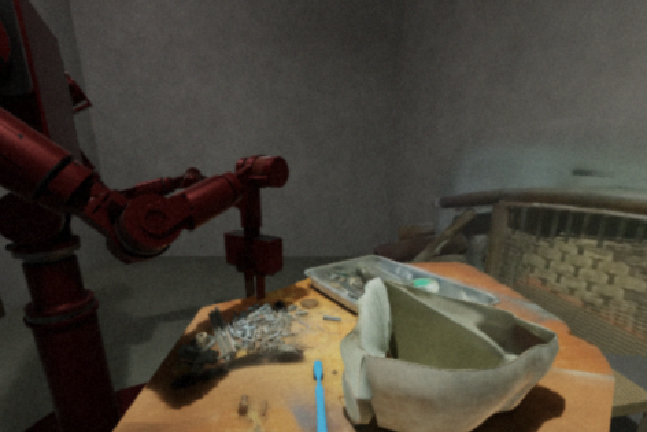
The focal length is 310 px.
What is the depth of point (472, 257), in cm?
196.3
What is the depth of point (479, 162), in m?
1.861
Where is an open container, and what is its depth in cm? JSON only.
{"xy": [429, 380], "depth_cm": 34.9}
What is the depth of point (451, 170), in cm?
213.4
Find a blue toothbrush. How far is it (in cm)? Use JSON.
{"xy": [317, 377], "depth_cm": 50.5}
